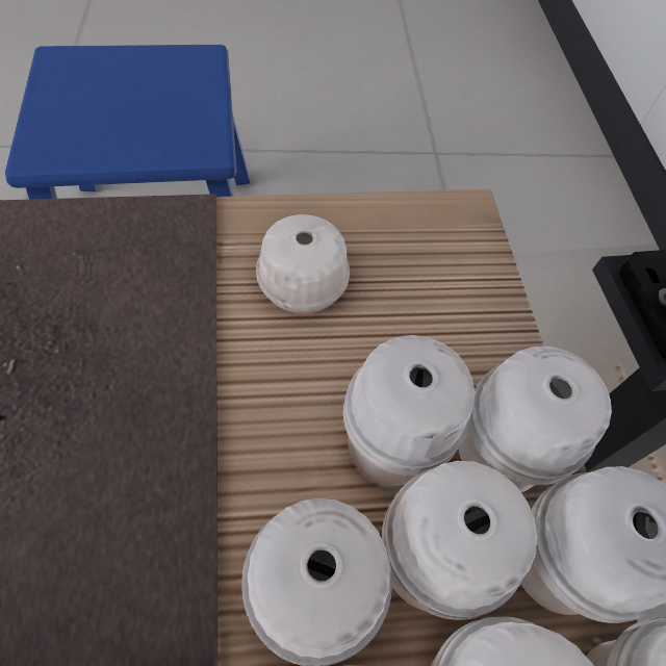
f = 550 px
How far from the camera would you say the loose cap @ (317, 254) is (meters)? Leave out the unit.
0.266

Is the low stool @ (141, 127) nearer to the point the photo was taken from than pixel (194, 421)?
no

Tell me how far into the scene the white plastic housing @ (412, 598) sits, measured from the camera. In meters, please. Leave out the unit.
0.183

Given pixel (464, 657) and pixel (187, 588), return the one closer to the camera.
pixel (464, 657)

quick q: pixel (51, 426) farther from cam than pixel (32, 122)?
no

